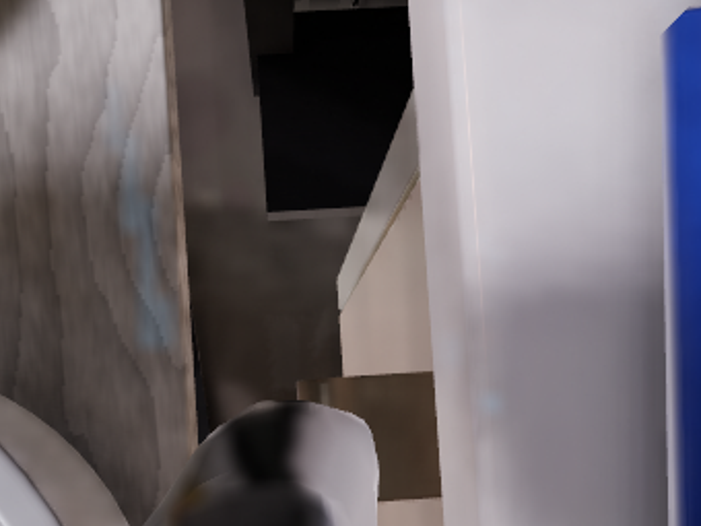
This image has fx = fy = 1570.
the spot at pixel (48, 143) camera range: 22.2 centimeters
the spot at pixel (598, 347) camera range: 13.8 centimeters
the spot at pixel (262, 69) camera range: 86.8 centimeters
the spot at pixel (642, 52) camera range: 14.0 centimeters
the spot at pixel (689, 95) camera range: 12.8 centimeters
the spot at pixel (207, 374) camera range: 96.6 centimeters
